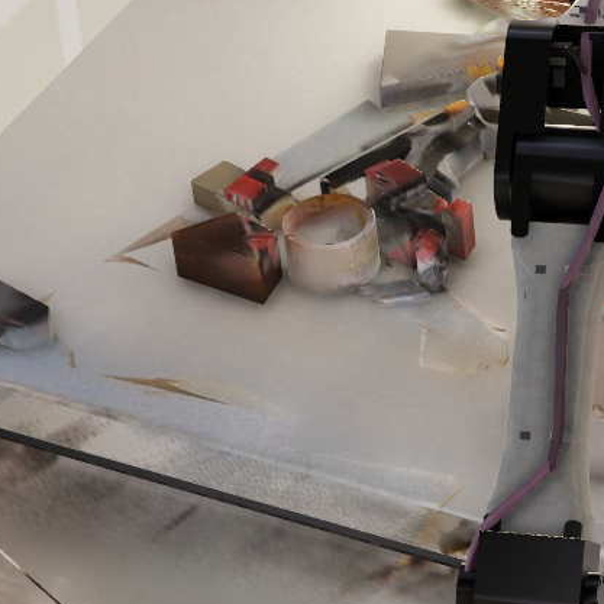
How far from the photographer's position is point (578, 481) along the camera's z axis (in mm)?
1908

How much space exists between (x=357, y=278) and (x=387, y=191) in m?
0.082

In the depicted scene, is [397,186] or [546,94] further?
[397,186]

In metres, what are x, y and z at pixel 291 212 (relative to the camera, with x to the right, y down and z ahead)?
(-0.008, -0.069, 2.408)

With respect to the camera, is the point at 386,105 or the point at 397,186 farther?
the point at 386,105

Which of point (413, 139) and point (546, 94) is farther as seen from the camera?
point (413, 139)

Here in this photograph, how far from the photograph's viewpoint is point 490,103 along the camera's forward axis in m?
2.523

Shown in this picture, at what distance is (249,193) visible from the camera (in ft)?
8.037

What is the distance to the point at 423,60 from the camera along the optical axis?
2.598 metres

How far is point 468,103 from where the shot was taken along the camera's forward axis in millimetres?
2502

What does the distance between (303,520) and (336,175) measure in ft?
1.015

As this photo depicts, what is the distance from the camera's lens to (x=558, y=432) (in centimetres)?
189.4

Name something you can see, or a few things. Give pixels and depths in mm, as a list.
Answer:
- black red hardware (428,231): 2390 mm
- dark reddish-brown block (223,244): 2385 mm

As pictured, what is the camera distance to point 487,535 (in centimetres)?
190.7

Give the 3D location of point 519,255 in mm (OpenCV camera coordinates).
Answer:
(135, -29, 1931)

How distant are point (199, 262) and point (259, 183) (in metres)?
0.094

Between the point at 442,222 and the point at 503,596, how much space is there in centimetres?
55.2

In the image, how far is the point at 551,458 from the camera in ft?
6.208
